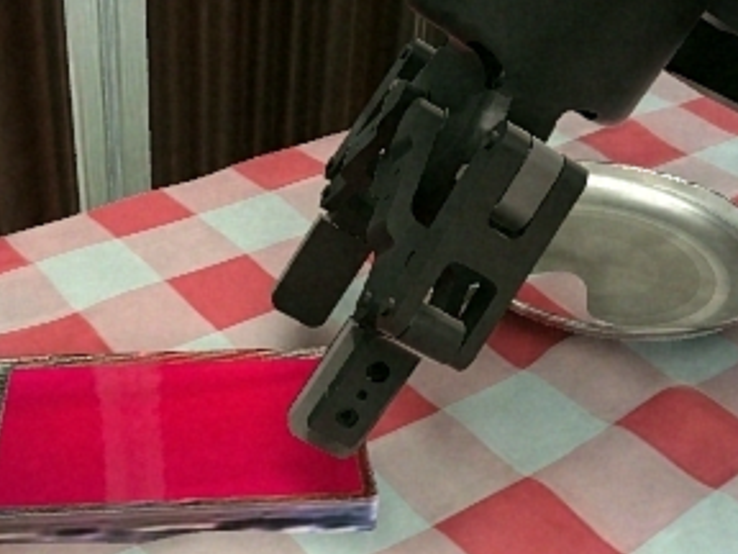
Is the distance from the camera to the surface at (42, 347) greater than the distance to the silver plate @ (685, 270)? no
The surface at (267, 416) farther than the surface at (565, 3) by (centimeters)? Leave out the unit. 6.5
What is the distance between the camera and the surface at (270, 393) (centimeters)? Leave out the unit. 36.3
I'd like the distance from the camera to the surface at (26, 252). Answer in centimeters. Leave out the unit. 45.2
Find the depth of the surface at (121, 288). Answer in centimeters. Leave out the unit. 43.0
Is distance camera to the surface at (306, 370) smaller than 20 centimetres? no
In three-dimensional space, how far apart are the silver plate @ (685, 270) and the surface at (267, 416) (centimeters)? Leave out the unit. 20.9
